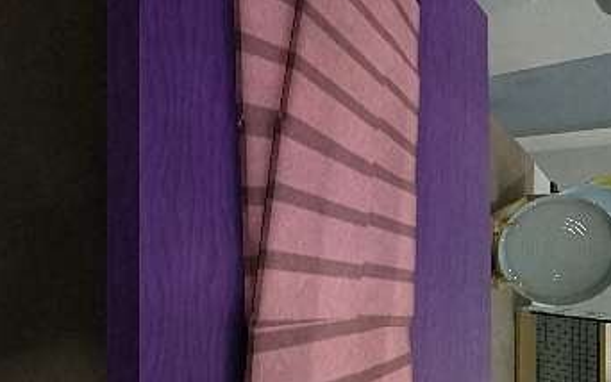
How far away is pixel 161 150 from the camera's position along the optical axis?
14.1 centimetres

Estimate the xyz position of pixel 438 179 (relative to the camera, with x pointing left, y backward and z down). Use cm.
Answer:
(-10.0, -31.2, -0.8)

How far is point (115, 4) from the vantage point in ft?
0.483

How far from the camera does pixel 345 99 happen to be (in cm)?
20.6

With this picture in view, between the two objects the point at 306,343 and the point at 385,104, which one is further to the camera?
the point at 385,104

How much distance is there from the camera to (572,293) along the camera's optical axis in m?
0.669

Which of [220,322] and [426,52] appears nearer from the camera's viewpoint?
[220,322]

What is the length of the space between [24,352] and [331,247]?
0.141 m

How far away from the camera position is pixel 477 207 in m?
0.380

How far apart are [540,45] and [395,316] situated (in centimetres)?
185.4

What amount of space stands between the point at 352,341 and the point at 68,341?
133 mm

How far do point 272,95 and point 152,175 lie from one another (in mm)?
60

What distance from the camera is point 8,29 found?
198 millimetres

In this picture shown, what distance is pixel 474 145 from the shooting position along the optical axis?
14.85 inches

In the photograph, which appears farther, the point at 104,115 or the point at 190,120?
the point at 104,115

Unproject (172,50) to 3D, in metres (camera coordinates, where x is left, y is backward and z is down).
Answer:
(0.042, -0.146, -0.045)

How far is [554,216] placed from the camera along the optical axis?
2.185 feet
